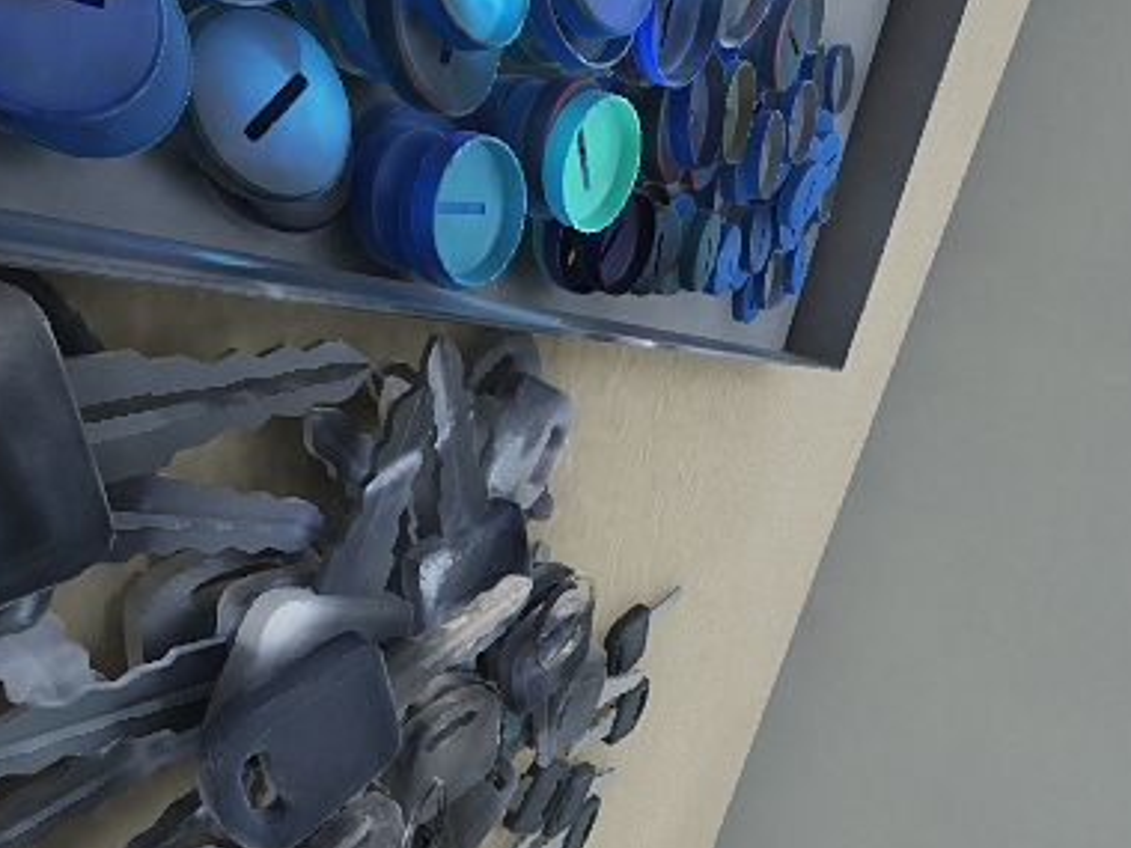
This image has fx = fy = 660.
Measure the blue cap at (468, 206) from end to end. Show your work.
Actual size ≈ 1.8 cm
Edge pixels: (468, 131), (468, 285)
Apparent size = 285 - 131 = 154 px
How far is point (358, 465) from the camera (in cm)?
9.5
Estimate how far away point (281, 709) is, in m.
0.08
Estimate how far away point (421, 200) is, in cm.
7.8
